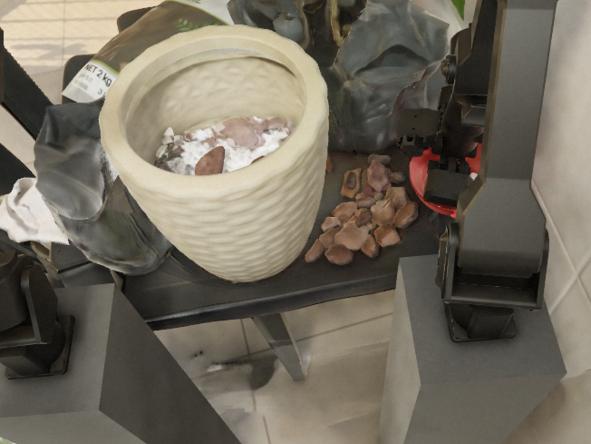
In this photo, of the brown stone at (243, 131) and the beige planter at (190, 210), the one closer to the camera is the beige planter.
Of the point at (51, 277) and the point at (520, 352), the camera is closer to the point at (520, 352).
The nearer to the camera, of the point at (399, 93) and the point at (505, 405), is the point at (505, 405).
